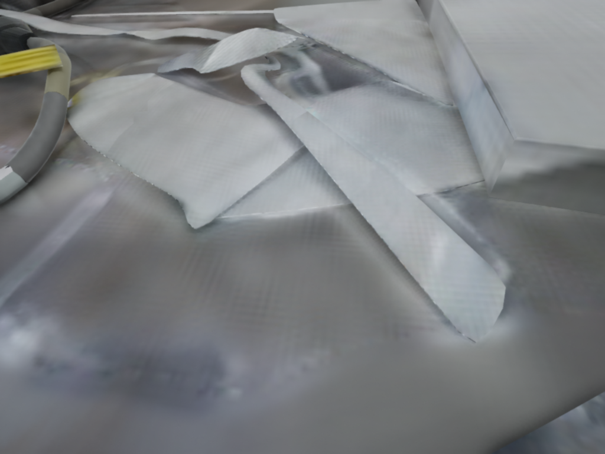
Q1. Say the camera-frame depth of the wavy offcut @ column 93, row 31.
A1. 235 millimetres

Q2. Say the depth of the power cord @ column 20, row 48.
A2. 196 millimetres

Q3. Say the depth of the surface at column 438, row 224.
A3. 85 millimetres

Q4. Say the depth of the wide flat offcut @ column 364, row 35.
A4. 185 millimetres

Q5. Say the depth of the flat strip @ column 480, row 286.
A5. 75 millimetres

